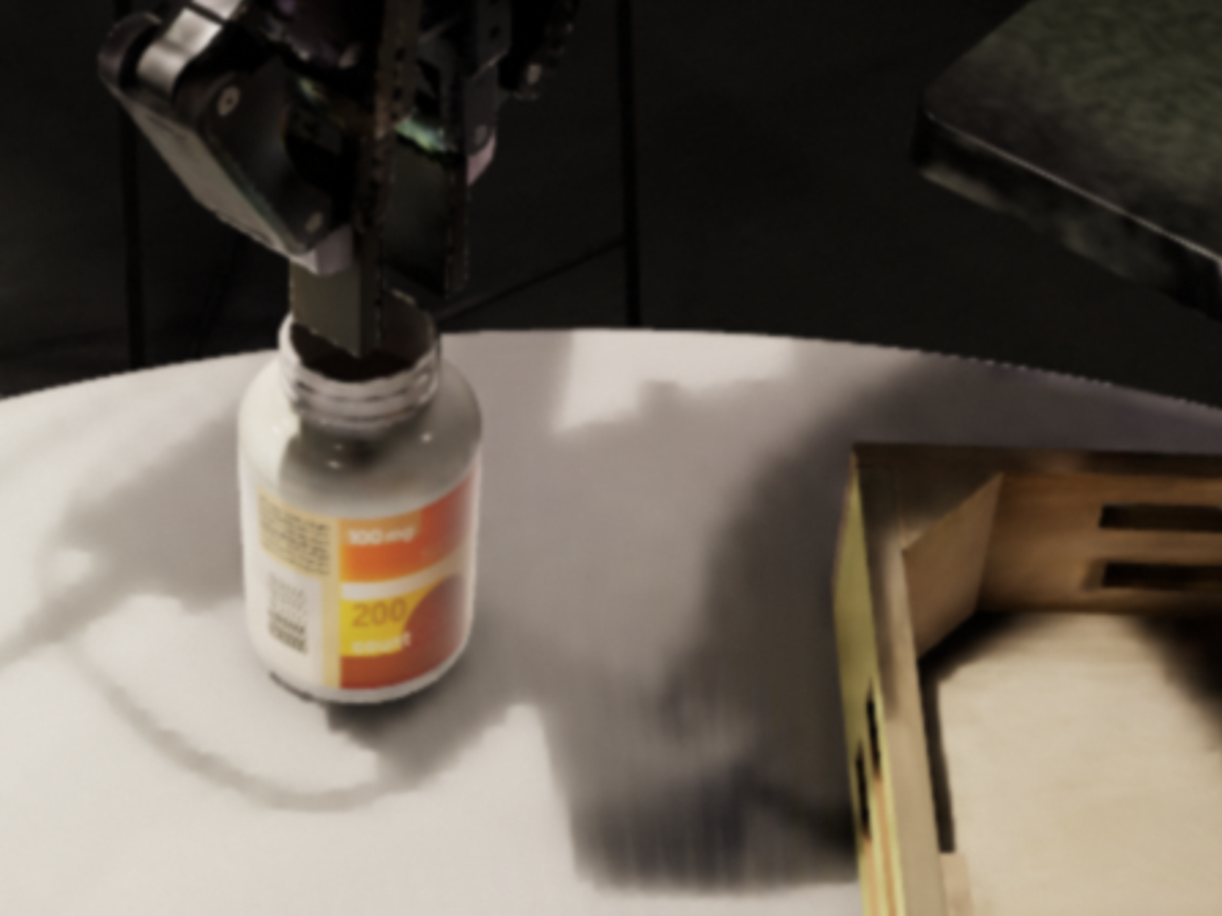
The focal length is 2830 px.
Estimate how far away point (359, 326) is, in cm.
61.5
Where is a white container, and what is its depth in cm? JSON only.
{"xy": [373, 444], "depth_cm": 63.9}
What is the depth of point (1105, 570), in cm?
72.0
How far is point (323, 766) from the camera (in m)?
0.67
